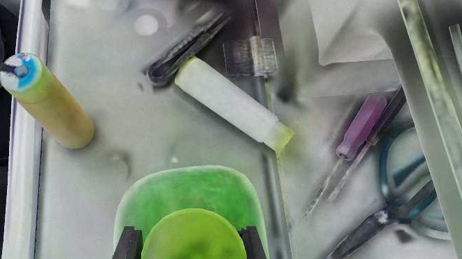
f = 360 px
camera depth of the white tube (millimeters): 335
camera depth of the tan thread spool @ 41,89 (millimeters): 250
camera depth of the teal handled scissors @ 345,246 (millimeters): 318
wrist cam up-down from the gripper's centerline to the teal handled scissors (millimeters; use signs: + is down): 119
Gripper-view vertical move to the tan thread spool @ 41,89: up
